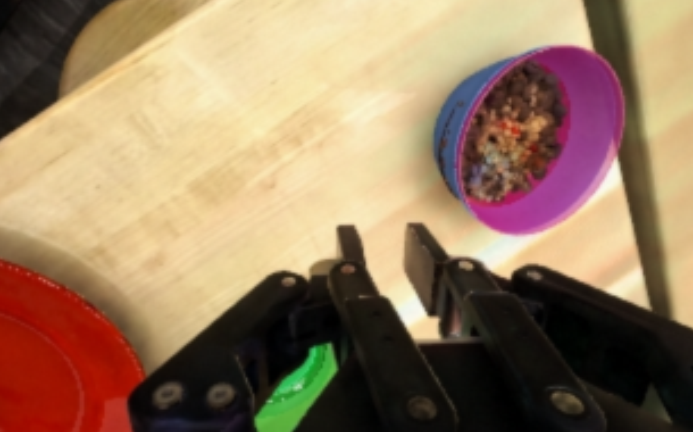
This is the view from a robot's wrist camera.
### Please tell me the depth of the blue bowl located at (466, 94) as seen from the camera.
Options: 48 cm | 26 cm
26 cm

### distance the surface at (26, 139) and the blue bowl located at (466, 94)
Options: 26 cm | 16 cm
26 cm

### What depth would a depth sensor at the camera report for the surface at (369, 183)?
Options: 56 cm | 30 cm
30 cm

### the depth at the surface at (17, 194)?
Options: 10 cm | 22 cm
22 cm

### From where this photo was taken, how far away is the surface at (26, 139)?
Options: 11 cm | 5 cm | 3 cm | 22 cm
22 cm

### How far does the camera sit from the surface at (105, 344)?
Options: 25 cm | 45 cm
25 cm

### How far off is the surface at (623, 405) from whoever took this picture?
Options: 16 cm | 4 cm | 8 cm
8 cm

